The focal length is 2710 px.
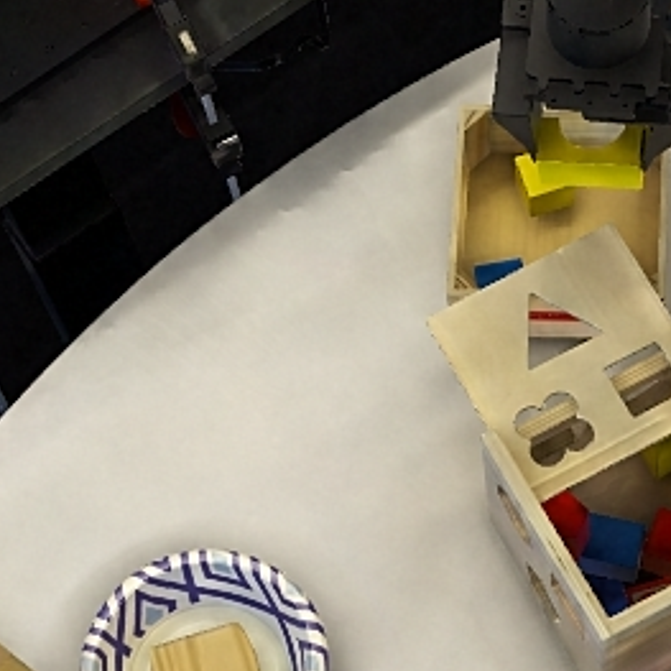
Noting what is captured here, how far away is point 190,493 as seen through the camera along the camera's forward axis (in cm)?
169.6

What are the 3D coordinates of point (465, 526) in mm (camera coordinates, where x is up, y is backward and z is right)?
(-118, -1671, 80)

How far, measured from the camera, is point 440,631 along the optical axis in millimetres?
1646

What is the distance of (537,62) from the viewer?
1.528 metres

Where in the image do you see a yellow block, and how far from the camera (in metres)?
(623, 159), 1.591 metres

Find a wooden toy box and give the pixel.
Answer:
[598,427]

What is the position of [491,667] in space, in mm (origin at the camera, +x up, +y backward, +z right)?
(-200, -1634, 94)

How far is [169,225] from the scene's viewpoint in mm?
2612

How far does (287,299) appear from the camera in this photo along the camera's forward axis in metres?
1.743

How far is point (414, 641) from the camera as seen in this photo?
1.645 metres

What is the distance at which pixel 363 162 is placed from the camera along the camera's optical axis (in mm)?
1777

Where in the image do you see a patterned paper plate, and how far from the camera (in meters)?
(202, 588), 1.652 meters

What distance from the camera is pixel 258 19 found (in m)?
1.657
